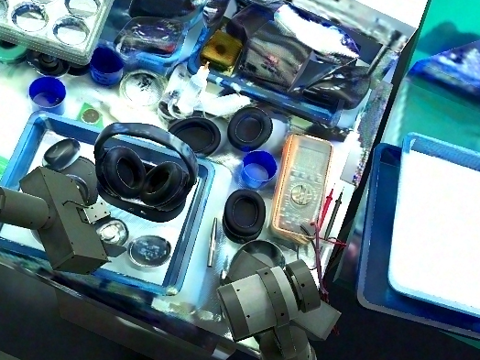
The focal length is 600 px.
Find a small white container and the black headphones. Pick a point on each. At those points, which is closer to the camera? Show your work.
Small white container: at (177, 80), depth ~ 118.1 cm
Black headphones: at (119, 174), depth ~ 102.2 cm
Comparison: 102.2 < 118.1
Closer to the camera: black headphones
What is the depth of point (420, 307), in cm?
112.5
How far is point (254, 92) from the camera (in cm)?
118.6
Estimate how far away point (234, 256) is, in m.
1.073
